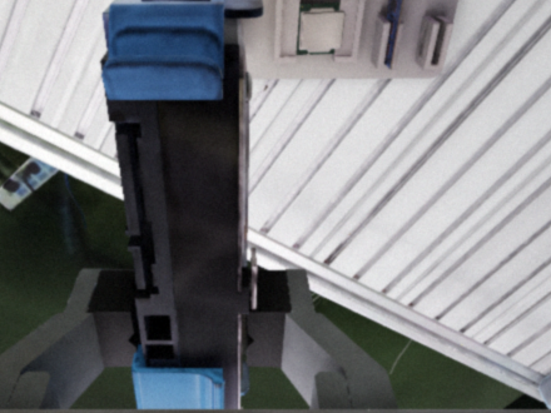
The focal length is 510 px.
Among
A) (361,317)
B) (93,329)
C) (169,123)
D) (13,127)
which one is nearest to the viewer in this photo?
(169,123)

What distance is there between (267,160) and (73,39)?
0.650ft

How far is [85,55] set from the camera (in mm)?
410

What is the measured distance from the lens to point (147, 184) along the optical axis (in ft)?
0.291

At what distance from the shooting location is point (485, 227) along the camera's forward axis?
1.759 ft

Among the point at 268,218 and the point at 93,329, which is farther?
the point at 268,218

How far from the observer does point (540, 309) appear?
0.607 m

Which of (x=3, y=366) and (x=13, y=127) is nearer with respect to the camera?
(x=3, y=366)

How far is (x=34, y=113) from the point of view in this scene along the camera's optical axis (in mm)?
440

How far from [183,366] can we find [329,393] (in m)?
0.039

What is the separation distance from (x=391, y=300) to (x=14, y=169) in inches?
44.85

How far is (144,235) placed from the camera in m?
0.100

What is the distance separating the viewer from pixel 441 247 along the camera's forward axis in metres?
0.546

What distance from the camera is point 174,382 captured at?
112mm

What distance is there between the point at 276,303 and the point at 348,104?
0.362m

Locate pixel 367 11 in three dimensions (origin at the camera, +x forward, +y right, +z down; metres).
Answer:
(0.405, 0.069, -0.148)

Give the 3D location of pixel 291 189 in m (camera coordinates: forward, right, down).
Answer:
(0.494, 0.014, -0.016)
